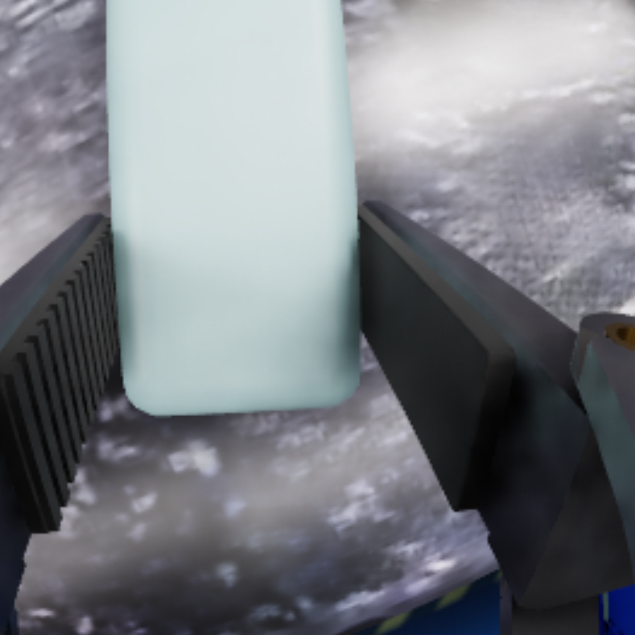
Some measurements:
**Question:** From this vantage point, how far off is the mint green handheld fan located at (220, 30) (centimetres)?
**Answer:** 8.7 cm.

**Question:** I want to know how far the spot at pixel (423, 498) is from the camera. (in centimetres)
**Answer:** The spot at pixel (423, 498) sits about 12.8 cm away.

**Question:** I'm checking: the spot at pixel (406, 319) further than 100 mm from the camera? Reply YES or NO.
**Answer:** NO.

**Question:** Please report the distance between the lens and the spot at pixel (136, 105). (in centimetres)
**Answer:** The camera is 8.6 cm from the spot at pixel (136, 105).

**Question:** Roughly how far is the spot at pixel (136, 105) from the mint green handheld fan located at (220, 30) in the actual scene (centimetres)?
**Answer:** About 2.0 cm.

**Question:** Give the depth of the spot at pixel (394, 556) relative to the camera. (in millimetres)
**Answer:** 129 mm from the camera.

